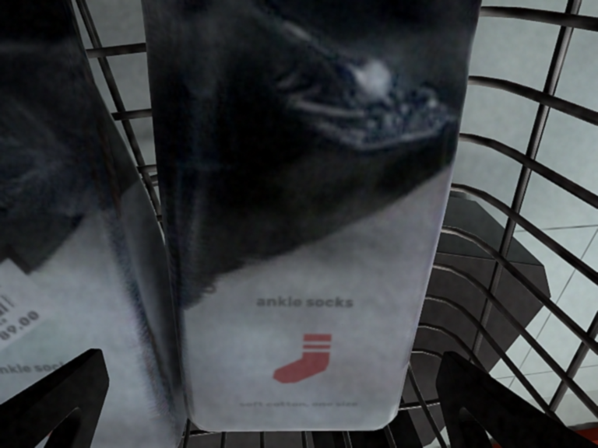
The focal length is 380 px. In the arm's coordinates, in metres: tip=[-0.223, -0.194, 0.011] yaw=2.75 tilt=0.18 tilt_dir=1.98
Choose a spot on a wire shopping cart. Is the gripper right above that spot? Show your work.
Wire shopping cart: at (547, 96)
Going straight down, the gripper lands at: (267, 297)
Gap right in the picture ≈ 0.086 m
Gap up in the picture ≈ 0.066 m
Picture right, in the arm's axes = (cos(yaw), sin(yaw)) = (cos(2.75), sin(2.75)) = (-0.924, 0.382)
Picture up, in the arm's axes = (-sin(yaw), cos(yaw)) = (-0.382, -0.924)
Move = gap right × picture right + gap up × picture up = 0.086 × (-0.924, 0.382) + 0.066 × (-0.382, -0.924) = (-0.105, -0.028) m
Target = tip + move = (-0.223, -0.194) + (-0.105, -0.028) = (-0.328, -0.222) m
Length of the move = √((-0.105)² + (-0.028)²) = 0.109 m
Lined up (within 0.02 m)? 0.109 ≥ 0.02, so no
